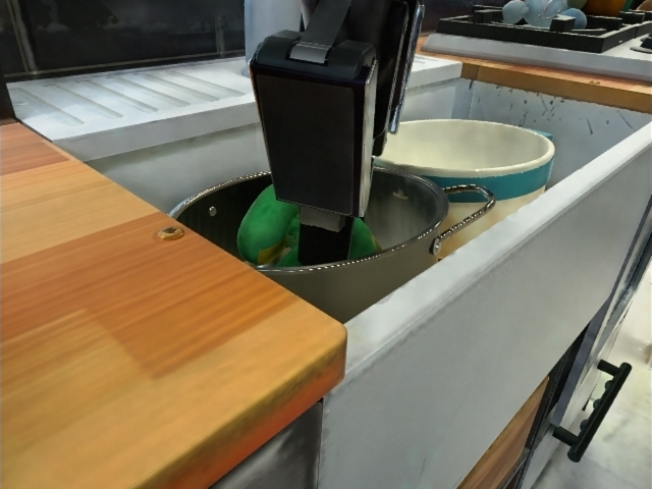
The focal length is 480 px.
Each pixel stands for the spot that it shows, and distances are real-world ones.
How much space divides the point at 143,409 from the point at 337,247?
0.419ft

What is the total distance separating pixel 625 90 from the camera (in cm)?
32.9

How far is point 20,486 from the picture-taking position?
0.068 m

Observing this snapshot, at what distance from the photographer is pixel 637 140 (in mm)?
274

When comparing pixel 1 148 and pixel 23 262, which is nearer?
pixel 23 262

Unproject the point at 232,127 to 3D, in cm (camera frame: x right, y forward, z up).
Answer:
(-5.1, 26.3, 6.4)

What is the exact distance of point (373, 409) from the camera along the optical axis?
0.128 meters

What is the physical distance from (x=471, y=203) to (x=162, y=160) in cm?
16.7

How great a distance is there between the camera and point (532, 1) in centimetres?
42.1

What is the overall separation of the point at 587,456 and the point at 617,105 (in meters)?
0.621

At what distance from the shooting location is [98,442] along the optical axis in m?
0.075

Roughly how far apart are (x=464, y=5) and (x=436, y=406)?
21.60 inches

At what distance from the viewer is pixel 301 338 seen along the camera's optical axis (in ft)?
0.318

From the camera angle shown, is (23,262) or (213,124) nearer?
(23,262)

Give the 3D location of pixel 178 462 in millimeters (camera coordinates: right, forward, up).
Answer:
(-22, 73, -33)

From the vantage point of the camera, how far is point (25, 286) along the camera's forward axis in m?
0.109

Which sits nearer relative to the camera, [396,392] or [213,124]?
[396,392]

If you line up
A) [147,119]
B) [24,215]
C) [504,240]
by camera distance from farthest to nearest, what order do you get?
1. [147,119]
2. [504,240]
3. [24,215]

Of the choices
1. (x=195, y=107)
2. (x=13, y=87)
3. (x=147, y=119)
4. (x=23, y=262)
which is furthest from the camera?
(x=13, y=87)

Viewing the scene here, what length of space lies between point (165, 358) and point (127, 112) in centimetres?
18.1

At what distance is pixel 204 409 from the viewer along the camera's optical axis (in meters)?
0.081

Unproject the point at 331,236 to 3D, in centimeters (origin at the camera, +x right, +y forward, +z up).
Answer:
(0.2, 19.9, 0.3)

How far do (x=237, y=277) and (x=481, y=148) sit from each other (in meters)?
0.299
